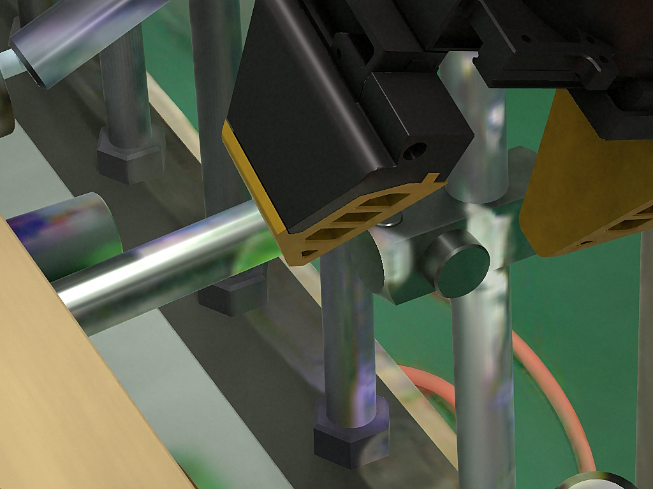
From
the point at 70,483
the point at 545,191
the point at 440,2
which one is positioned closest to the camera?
the point at 440,2

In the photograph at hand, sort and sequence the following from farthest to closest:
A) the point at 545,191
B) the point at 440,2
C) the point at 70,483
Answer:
the point at 70,483, the point at 545,191, the point at 440,2

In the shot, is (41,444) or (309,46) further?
(41,444)

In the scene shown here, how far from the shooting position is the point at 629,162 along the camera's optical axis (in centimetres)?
62.5

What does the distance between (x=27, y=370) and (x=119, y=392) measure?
3.4 centimetres

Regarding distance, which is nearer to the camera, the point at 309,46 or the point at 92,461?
the point at 309,46

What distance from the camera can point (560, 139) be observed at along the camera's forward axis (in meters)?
0.646

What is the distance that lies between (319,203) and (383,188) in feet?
0.051

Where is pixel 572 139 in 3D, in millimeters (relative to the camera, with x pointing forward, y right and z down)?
(642, 66, -28)

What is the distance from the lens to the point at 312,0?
57.0 centimetres

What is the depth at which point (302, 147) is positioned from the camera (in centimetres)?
55.9

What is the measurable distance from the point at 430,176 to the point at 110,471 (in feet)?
0.808

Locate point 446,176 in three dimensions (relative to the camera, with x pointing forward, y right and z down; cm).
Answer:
(55.6, 2.8, -1.6)

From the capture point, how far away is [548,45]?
0.540m

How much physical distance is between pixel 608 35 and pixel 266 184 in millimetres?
88

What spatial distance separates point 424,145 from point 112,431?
0.265 meters

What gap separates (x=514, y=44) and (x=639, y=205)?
0.103 metres

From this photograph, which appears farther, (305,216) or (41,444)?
(41,444)

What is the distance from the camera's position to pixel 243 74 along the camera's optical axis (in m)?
0.577

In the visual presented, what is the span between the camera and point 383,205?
0.567 metres

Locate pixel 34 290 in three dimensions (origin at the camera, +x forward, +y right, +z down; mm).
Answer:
(836, -101, 16)

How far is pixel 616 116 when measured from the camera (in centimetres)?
56.0

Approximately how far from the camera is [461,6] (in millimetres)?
540
